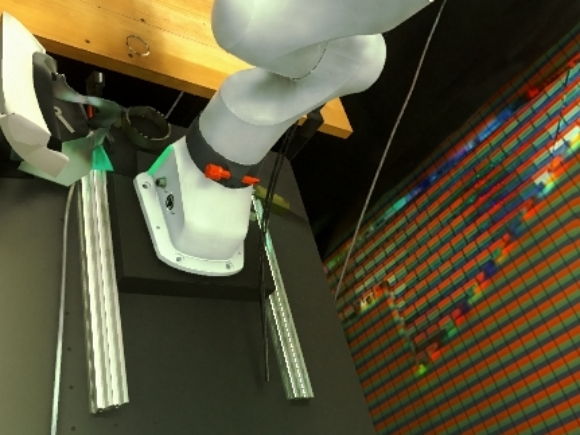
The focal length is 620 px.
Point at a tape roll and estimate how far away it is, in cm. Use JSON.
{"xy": [125, 121], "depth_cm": 105.3}
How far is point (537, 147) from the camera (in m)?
1.422
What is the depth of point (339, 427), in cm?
95.6
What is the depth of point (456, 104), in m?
1.500
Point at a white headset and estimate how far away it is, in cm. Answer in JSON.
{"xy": [23, 101], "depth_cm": 74.0}
